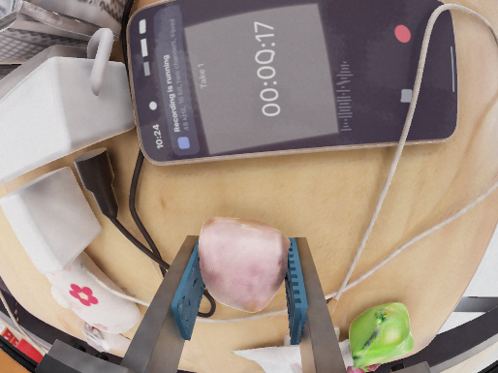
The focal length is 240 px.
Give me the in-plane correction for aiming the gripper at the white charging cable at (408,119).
Needs 75mm right and 65mm up to point at the white charging cable at (408,119).

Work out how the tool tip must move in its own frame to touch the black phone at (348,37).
The move is 44mm right, 99mm up and 13mm forward.

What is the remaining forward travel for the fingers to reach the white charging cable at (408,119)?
About 9mm along the axis.

